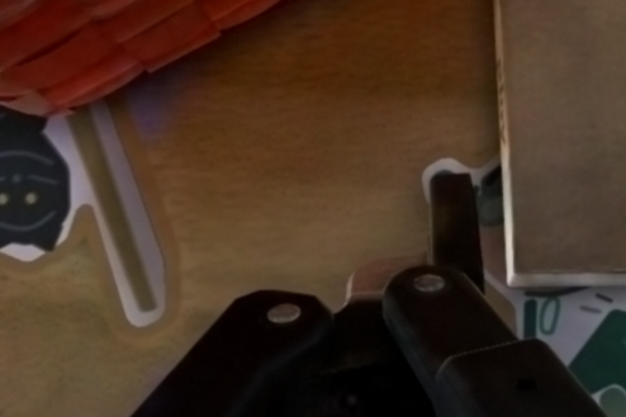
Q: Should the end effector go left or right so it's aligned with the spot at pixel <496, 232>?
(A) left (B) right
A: (A) left
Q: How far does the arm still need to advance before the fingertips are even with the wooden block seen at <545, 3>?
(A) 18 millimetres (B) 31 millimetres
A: (B) 31 millimetres
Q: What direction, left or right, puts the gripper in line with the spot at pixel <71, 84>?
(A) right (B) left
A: (B) left
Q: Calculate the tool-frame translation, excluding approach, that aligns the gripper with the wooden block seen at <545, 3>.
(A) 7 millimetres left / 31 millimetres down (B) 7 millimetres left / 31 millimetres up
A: (B) 7 millimetres left / 31 millimetres up
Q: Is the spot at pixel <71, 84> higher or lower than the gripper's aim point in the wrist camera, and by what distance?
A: 20 millimetres up
